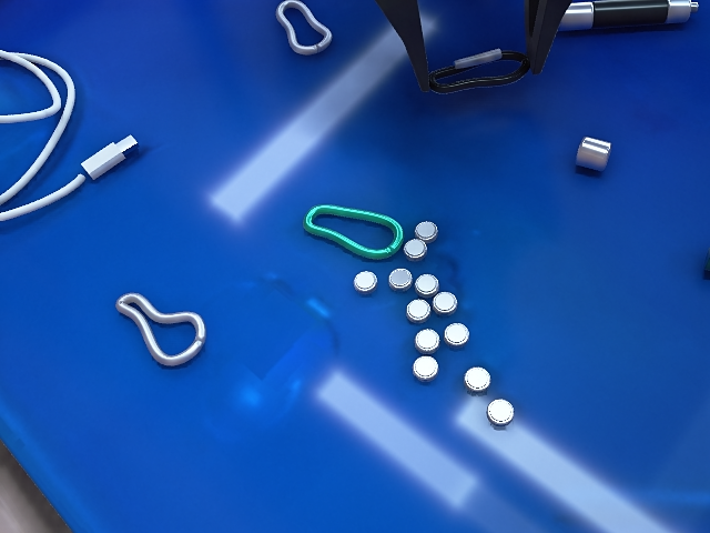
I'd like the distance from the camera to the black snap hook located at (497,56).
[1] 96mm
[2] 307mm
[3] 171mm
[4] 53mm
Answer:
2
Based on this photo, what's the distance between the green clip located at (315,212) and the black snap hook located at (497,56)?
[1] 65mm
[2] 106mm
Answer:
2
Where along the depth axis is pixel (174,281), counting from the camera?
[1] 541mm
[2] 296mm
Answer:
2
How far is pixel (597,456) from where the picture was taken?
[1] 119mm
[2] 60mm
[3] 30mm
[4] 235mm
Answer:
4
